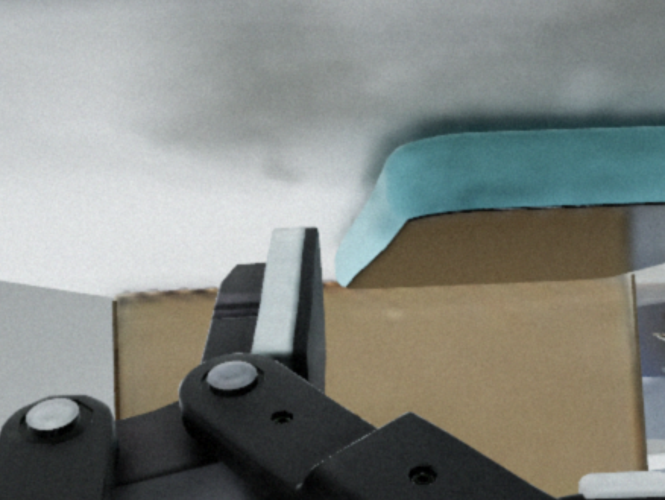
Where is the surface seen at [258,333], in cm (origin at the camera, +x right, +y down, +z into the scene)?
(-0.9, 1.0, 12.5)

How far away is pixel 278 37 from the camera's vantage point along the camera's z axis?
8.9 centimetres

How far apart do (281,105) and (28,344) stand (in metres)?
0.83

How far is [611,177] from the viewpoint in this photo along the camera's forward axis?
0.12 metres

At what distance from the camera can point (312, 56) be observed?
0.10 m

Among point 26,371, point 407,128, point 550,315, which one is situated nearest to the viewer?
point 407,128

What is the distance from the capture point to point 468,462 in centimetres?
9.2

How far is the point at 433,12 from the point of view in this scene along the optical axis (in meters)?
0.08

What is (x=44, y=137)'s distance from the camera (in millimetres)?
124

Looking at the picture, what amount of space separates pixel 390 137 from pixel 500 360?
23.5 centimetres

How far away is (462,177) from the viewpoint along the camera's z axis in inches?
4.81

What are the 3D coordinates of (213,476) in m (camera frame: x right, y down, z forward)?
(-0.013, 0.024, 0.111)

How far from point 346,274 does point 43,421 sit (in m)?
0.12

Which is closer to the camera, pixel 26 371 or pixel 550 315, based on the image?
pixel 550 315

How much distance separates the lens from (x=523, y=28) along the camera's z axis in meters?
0.09

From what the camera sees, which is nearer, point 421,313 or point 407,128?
point 407,128

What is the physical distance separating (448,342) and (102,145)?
0.796 feet
